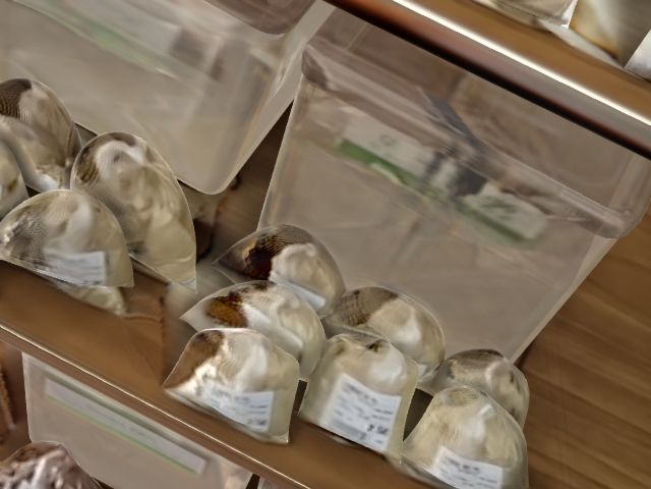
Q1. Could you estimate how far the filled bag at [166, 240] is from the camera?
A. 43.0 centimetres
B. 76.3 centimetres
A1. B.

Q2. Please tell me the depth of the spot at [458, 445] as seen from the camera.
A. 106.6 centimetres
B. 71.8 centimetres
A2. B.

Q3. Quick one: depth of the spot at [650, 36]?
A. 45.2 centimetres
B. 162.2 centimetres
C. 85.6 centimetres
D. 23.8 centimetres
A3. A.

Q4. Is the spot at [144, 199] nearer the camera than the spot at [627, 66] is?
A. No
B. Yes
A4. A.

Q5. Between the spot at [650, 36] and the filled bag at [166, 240], how far is it?
A. 38.5 centimetres
B. 12.8 centimetres
C. 22.2 centimetres
D. 7.4 centimetres
A5. A.

